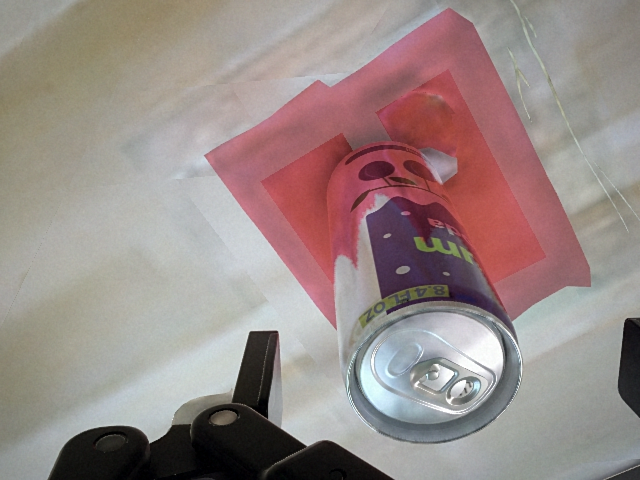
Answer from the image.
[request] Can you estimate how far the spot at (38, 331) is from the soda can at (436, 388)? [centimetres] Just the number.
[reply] 24
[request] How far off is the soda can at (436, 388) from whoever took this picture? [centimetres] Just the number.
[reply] 19
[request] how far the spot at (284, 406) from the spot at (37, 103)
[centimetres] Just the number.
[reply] 21
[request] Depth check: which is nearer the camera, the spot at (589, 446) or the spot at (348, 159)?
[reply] spot at (348, 159)
